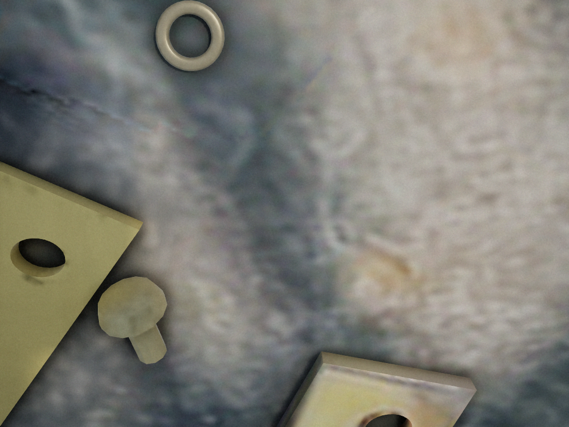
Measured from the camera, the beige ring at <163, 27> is 0.093 m away.
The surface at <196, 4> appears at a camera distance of 0.092 m.
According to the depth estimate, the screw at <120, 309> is 0.098 m from the camera.
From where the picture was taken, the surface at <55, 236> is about 0.100 m away.
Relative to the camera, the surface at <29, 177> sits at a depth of 0.099 m.
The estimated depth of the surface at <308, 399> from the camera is 0.111 m.
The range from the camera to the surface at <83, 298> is 0.103 m.
